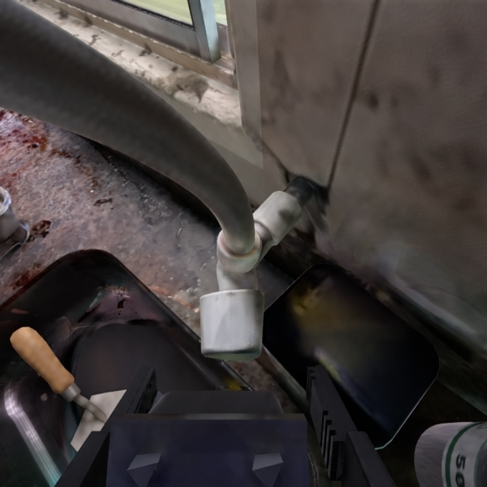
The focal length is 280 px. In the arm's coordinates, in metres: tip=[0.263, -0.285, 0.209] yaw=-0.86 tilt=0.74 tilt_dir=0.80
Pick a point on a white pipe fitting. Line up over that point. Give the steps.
White pipe fitting: pixel (222, 311)
Spot straight below the gripper: (254, 392)
Error right in the picture ≈ -0.012 m
Error up in the picture ≈ 0.040 m
Picture right, in the arm's axes = (cos(yaw), sin(yaw)) = (cos(-0.86), sin(-0.86)) = (0.652, -0.758)
Picture up, in the arm's axes = (-sin(yaw), cos(yaw)) = (0.758, 0.652)
Move = error right × picture right + error up × picture up = -0.012 × (0.652, -0.758) + 0.040 × (0.758, 0.652) = (0.022, 0.035) m
Goal = tip + move = (0.263, -0.285) + (0.022, 0.035) = (0.285, -0.250) m
Distance to move = √(0.022² + 0.035²) = 0.041 m
Lined up before moving (within 0.02 m)? 0.041 ≥ 0.02, so no
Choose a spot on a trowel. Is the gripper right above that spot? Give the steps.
Trowel: pixel (93, 416)
Spot straight below the gripper: (254, 392)
Error right in the picture ≈ -0.246 m
Error up in the picture ≈ -0.030 m
Picture right, in the arm's axes = (cos(yaw), sin(yaw)) = (cos(-0.86), sin(-0.86)) = (0.652, -0.758)
Picture up, in the arm's axes = (-sin(yaw), cos(yaw)) = (0.758, 0.652)
Move = error right × picture right + error up × picture up = -0.246 × (0.652, -0.758) + (-0.030) × (0.758, 0.652) = (-0.183, 0.167) m
Goal = tip + move = (0.263, -0.285) + (-0.183, 0.167) = (0.080, -0.118) m
Distance to move = √((-0.183)² + 0.167²) = 0.248 m
Lined up (within 0.02 m)? 0.248 ≥ 0.02, so no
